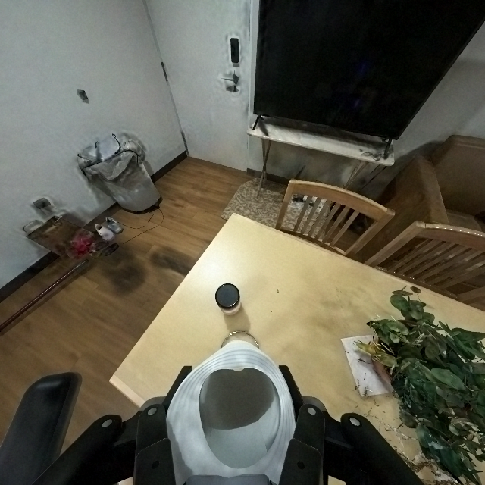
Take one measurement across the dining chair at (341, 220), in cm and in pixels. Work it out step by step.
True span ≈ 46.6 cm
Edges: (284, 198), (375, 234)
Span in pixels = √((375 − 284)² + (234 − 198)²) = 98 px
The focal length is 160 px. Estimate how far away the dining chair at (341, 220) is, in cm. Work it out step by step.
Distance = focal length × true span ÷ span in pixels = 160 × 46.6 ÷ 98 = 76.1 cm
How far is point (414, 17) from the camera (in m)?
0.781
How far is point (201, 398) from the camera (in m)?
0.096
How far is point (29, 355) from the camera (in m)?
1.126
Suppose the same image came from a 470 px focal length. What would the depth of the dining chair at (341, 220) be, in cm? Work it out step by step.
Distance = focal length × true span ÷ span in pixels = 470 × 46.6 ÷ 98 = 223.5 cm
